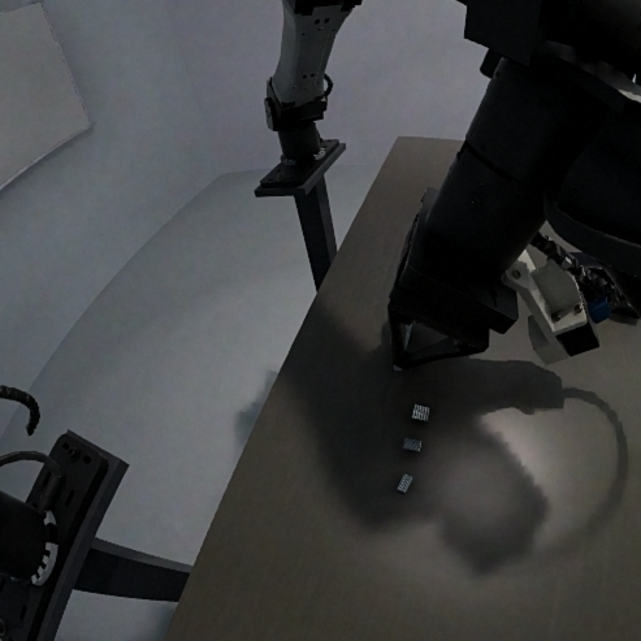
The spot at [163, 273] sits 1875 mm from the camera.
When the spot at [564, 103] and the spot at [576, 472] are compared by camera distance, the farther is the spot at [576, 472].
Measured from the camera, the spot at [531, 548] is 150 mm away.
As far as I can tell, the spot at [272, 330] is 1381 mm from the camera.
